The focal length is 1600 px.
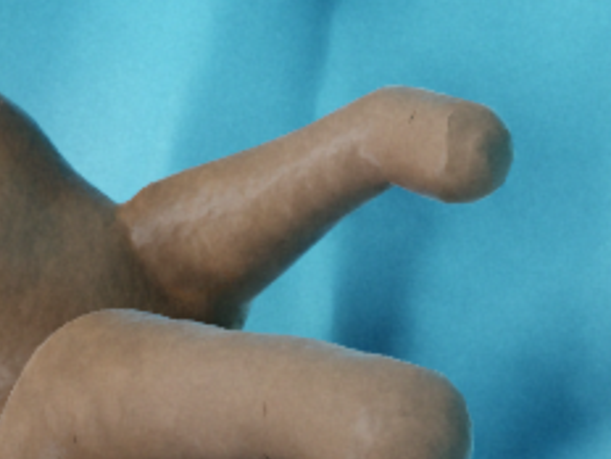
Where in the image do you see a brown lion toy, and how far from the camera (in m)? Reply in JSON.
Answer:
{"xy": [40, 323], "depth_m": 0.107}

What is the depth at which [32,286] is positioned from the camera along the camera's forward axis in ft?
0.356

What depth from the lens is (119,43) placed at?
6.78 inches

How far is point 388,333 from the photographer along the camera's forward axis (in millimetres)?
150

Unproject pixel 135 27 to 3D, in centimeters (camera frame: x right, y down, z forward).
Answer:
(-1.8, -2.2, 17.0)

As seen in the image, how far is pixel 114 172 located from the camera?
0.173 metres

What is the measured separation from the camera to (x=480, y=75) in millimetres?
143

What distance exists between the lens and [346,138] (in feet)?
0.360

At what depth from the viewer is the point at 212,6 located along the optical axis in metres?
0.163

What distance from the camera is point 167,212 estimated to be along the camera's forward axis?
0.375 ft
